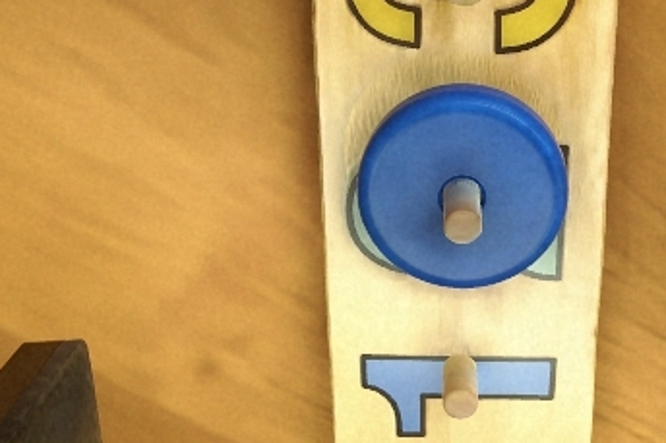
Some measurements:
For the fingers to point straight at the spot at pixel (517, 194), how much horizontal and vertical travel is needed?
It needs 0.5 inches to the right and 0.1 inches up.
What left/right and up/down correction puts the blue disc dead ahead of the jaws?
Move 0.6 inches to the right and 0.1 inches up to align with the blue disc.
Compute the distance along the gripper's forward axis from the finger tips to the blue disc.
1.8 inches from the fingertips.
How far does the hand need to go straight ahead to be even with the spot at pixel (517, 194)?
Around 1.8 inches to go.
